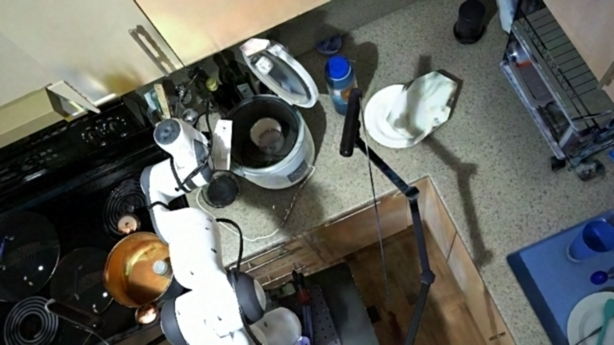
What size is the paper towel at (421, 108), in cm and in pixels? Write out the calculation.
Real size ≈ 23.6 cm
Endpoints: (407, 136), (441, 74)
Size in the image = sqrt((441 - 407)^2 + (136 - 74)^2) = 71 px
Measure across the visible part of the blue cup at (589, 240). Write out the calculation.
Real size ≈ 8.7 cm
Endpoints: (584, 226), (595, 256)
Size in the image = sqrt((595 - 584)^2 + (256 - 226)^2) = 32 px
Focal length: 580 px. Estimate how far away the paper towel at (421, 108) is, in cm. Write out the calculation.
Depth = focal length * real size / size in the image = 580 * 23.6 / 71 = 192.8 cm
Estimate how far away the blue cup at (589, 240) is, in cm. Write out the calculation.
Depth = focal length * real size / size in the image = 580 * 8.7 / 32 = 157.7 cm
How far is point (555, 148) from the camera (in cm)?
180.6
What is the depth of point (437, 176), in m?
1.877
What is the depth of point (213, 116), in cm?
208.7
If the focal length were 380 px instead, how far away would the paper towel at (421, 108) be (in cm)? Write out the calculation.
Depth = focal length * real size / size in the image = 380 * 23.6 / 71 = 126.3 cm
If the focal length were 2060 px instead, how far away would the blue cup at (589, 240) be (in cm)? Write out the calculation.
Depth = focal length * real size / size in the image = 2060 * 8.7 / 32 = 560.1 cm
